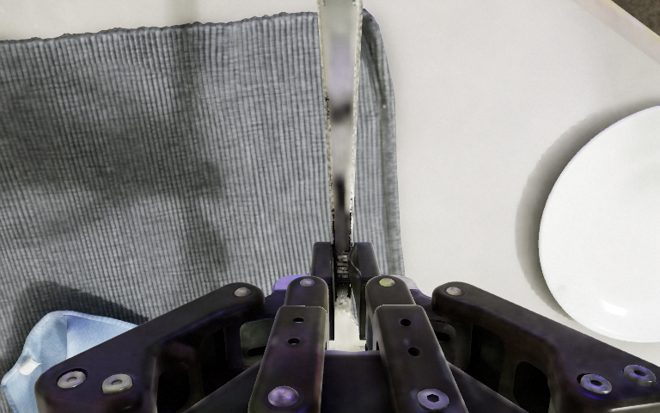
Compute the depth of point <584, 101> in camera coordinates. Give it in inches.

9.8 in

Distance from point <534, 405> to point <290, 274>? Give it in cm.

18.0 cm

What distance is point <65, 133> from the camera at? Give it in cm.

25.6 cm

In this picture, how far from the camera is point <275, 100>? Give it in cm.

24.9 cm

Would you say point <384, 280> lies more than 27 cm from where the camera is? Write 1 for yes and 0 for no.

0

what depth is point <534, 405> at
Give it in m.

0.113 m

